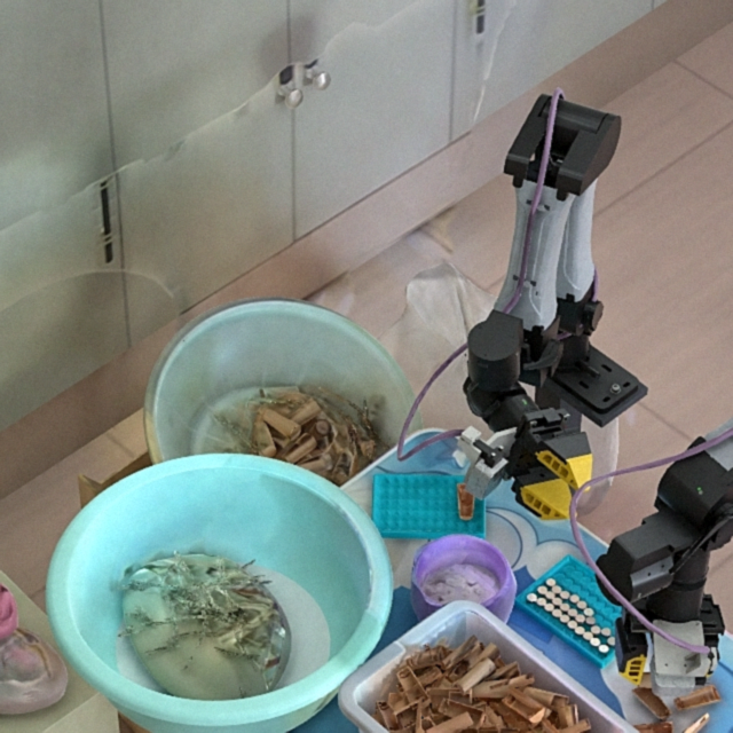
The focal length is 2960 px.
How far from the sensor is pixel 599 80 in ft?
15.314

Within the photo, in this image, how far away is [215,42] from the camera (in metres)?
3.906

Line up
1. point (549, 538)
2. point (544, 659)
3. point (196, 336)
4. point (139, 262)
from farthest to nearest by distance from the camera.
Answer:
point (139, 262), point (196, 336), point (549, 538), point (544, 659)

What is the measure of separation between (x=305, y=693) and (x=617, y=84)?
1863 mm

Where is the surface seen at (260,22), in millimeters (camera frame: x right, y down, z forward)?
(-141, -459, 3951)

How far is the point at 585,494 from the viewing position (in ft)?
13.009

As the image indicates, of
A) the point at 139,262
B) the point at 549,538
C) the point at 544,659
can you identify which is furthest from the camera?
the point at 139,262

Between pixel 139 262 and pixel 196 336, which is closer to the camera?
pixel 196 336

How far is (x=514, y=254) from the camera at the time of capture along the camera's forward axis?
3.293 metres

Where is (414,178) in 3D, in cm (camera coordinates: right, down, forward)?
(7.1, -28.2, 443.8)

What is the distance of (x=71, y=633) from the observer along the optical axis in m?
3.147

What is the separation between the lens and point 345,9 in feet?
13.359

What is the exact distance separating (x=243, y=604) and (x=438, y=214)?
138.7 centimetres

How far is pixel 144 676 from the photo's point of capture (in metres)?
3.250

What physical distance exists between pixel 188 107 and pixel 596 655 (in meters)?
1.068

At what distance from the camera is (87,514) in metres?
3.262

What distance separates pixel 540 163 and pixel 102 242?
0.883 m

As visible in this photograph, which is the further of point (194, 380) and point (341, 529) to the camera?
point (194, 380)

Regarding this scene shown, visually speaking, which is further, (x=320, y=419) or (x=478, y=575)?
(x=320, y=419)

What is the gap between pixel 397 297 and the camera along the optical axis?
14.491 feet

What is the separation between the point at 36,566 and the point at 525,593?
3.156ft

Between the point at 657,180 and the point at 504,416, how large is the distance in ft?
4.578

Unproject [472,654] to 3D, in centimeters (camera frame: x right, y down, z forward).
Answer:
(11.3, 30.8, 316.1)
